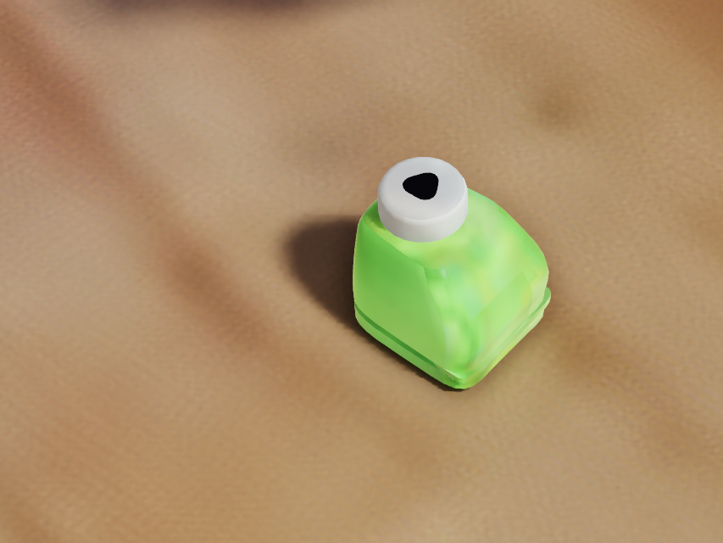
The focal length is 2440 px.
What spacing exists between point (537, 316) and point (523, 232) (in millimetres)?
19

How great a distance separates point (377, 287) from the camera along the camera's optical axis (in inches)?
16.84

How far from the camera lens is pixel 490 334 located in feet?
1.388

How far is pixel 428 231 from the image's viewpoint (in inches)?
16.44

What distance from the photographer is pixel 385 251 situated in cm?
42.2

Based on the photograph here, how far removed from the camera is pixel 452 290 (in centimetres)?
41.8

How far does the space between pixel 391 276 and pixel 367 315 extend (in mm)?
15

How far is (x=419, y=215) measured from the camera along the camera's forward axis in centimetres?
41.6

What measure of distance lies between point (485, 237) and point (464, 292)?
0.011m

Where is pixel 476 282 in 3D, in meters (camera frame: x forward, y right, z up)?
(0.420, 0.020, -0.002)

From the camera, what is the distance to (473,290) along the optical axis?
0.420m

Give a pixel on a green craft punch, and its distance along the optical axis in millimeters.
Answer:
(451,277), 418 millimeters

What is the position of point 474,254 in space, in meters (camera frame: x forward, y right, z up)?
(0.421, 0.019, 0.003)

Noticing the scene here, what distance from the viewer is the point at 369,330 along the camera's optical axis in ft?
1.440
